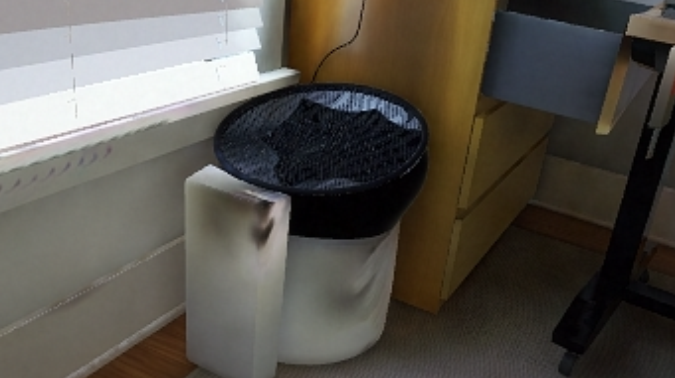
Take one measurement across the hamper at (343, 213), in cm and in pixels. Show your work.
Physical span: about 54.9 cm
Edges: (304, 85), (380, 334)
Span in the image = sqrt((380 - 304)^2 + (334 - 85)^2) = 260 px
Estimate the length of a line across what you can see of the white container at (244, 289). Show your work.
Physical span: about 17.9 cm
Edges: (186, 274), (282, 282)
Span in the image = sqrt((282 - 186)^2 + (282 - 274)^2) = 96 px
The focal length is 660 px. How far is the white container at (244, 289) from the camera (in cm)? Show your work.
Distance = focal length * physical span / span in the image = 660 * 17.9 / 96 = 123.1 cm
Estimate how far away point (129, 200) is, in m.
1.197
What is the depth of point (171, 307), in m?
1.388
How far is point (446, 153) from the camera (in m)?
1.394
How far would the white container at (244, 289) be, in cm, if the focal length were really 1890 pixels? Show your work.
Distance = focal length * physical span / span in the image = 1890 * 17.9 / 96 = 352.4 cm
